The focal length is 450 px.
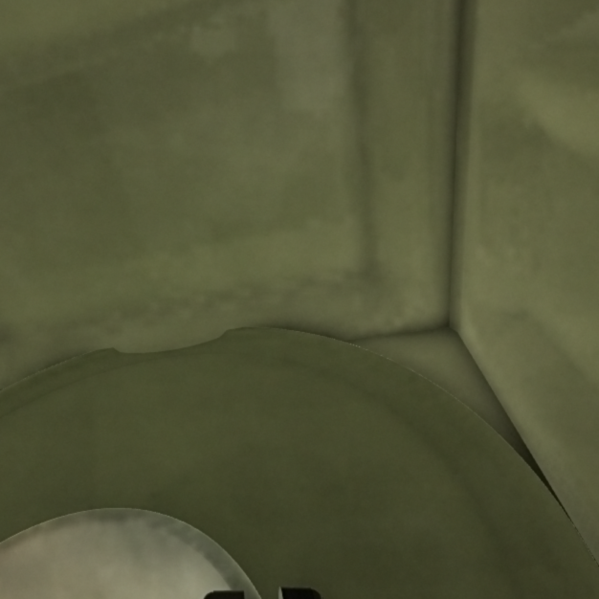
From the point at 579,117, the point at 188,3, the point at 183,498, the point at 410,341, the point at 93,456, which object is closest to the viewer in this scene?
the point at 579,117

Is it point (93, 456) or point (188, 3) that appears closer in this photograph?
point (93, 456)

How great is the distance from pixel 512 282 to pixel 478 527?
9.4 cm

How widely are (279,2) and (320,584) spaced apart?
21.9 cm

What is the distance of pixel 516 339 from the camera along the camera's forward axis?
0.607ft

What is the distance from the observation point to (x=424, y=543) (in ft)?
0.431

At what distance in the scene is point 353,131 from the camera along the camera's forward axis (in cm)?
22.7

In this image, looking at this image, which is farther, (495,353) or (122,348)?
(122,348)

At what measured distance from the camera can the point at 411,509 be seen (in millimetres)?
142

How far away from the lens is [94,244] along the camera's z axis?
242 mm

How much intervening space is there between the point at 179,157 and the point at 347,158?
0.266 ft

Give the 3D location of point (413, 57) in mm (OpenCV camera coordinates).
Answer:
(40, -89, 198)

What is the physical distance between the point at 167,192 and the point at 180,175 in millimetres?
11

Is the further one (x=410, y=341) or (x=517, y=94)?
(x=410, y=341)

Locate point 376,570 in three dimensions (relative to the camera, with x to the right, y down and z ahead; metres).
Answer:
(0.022, 0.080, 0.125)

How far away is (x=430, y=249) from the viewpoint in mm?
227

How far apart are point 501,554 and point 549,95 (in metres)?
0.127

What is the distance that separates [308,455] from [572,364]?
0.091 meters

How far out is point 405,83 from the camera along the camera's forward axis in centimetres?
20.4

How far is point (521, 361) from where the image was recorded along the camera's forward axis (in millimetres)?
178

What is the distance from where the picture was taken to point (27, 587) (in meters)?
0.092

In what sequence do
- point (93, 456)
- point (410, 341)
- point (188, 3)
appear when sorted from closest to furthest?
1. point (93, 456)
2. point (188, 3)
3. point (410, 341)

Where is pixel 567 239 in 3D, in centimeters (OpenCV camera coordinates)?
(7.8, -1.5, 15.3)
